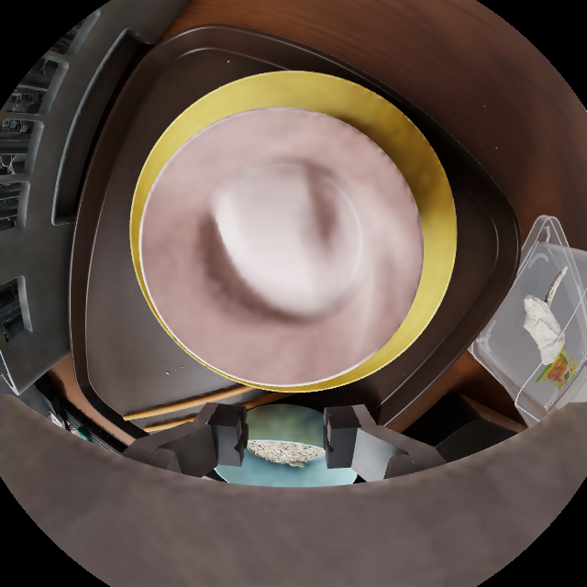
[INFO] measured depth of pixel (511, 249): 11 cm.
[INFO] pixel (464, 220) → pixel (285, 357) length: 14 cm.
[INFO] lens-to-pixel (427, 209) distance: 11 cm.
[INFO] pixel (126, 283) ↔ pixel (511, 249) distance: 28 cm.
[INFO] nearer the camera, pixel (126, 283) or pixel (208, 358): Pixel (208, 358).
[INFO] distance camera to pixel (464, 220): 12 cm.
